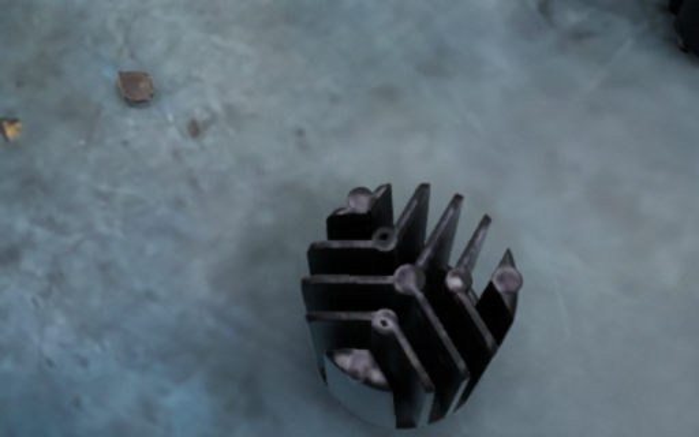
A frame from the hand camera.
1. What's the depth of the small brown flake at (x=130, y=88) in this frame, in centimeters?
~25.8 centimeters
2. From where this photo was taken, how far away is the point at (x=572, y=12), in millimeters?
~263 millimeters
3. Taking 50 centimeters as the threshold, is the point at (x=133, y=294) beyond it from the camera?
no
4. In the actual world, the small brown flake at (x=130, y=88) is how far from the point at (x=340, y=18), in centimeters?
~7.2 centimeters
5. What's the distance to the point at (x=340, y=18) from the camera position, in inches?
~10.5 inches
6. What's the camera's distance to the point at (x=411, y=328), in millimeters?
~185 millimeters
